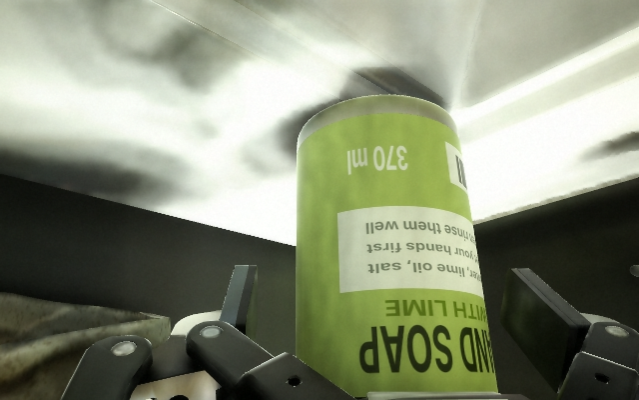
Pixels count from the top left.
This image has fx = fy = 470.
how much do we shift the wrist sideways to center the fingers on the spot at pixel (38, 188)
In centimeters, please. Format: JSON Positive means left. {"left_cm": 15.8}
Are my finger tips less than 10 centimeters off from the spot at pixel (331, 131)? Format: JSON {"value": true}
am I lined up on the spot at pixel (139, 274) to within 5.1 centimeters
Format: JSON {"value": false}
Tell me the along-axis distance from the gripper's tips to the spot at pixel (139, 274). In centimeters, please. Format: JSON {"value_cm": 8.4}
